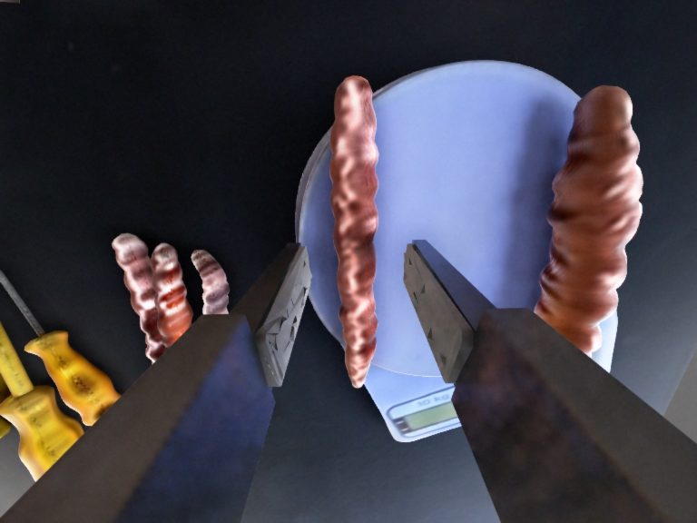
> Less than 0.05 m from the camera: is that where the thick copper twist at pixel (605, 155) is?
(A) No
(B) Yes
A
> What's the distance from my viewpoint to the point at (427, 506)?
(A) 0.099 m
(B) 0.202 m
B
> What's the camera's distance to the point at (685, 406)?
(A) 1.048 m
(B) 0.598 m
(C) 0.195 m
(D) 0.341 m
B
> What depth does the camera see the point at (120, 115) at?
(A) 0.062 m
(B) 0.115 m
B
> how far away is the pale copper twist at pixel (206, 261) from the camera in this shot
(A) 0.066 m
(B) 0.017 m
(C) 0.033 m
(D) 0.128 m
D
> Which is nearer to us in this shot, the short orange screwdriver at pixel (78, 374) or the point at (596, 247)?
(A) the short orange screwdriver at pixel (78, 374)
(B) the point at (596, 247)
B
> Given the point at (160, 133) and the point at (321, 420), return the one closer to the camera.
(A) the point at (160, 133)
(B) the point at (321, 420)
A
